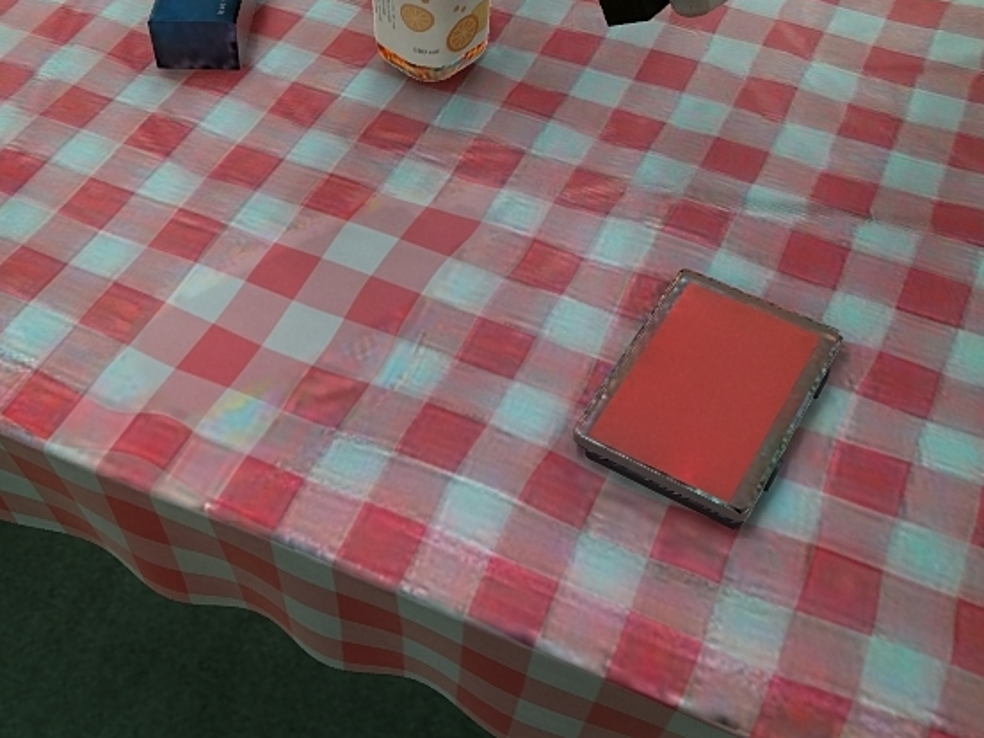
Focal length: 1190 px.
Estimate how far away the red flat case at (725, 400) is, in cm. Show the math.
True size ≈ 8.4 cm
Edge pixels: (624, 350), (791, 433)
Size in the image = √((791 - 624)² + (433 - 350)²) = 186 px
Depth = focal length × true size / size in the image = 1190 × 8.4 / 186 = 53.7 cm
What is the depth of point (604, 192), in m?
0.65
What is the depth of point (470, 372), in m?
0.58
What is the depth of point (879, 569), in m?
0.50
